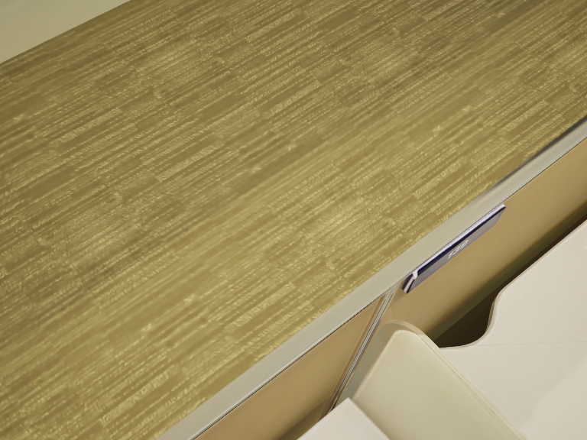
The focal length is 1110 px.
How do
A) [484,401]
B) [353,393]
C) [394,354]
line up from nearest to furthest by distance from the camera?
[484,401] → [394,354] → [353,393]

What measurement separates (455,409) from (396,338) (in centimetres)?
13.8

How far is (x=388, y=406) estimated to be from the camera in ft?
5.894

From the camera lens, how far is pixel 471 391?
5.258 ft

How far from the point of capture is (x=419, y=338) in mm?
1635

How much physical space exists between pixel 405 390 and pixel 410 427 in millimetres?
78

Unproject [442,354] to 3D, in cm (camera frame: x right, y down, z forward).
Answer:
(21.8, 19.8, 162.2)

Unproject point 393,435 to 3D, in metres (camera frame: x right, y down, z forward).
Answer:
(0.165, 0.355, 1.830)

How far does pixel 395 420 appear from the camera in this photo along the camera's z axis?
180.1cm

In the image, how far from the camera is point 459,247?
1.714 m

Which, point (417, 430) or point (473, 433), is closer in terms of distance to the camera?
point (473, 433)

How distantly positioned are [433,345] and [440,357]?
20 millimetres

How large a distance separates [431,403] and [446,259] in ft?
0.730

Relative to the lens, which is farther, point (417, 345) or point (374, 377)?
point (374, 377)

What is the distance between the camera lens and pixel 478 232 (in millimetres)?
1737

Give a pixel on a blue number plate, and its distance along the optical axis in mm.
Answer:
[486,224], 1734 mm

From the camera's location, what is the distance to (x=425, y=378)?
5.500 ft

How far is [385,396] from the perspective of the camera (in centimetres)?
178.7
